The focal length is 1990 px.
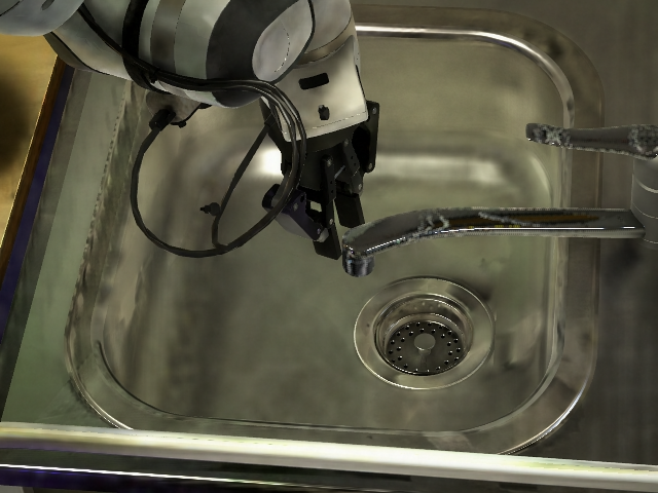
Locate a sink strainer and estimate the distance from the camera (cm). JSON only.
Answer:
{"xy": [404, 331], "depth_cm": 170.5}

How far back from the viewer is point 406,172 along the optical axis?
1.773 m

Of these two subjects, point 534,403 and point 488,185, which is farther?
point 488,185

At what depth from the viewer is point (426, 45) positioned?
169.0 centimetres

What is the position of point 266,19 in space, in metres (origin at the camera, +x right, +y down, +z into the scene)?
(-0.042, -0.152, 1.330)

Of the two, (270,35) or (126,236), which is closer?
(270,35)

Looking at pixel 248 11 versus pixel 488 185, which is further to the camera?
pixel 488 185

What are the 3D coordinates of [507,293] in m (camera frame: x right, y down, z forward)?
(0.151, 0.040, 1.685)

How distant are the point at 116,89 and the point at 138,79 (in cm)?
29.4

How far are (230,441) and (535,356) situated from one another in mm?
360

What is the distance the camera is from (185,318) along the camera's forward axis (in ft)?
5.521

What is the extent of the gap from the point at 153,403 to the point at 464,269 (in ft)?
0.966

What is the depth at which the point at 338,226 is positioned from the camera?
5.728ft

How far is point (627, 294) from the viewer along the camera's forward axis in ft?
4.894

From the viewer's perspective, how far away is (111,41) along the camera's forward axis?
53.07 inches

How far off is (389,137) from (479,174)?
3.42 inches

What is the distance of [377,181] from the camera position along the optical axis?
1773mm

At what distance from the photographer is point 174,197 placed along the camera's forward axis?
1.729 metres

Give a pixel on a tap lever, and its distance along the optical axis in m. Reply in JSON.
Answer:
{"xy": [642, 141], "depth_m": 1.450}
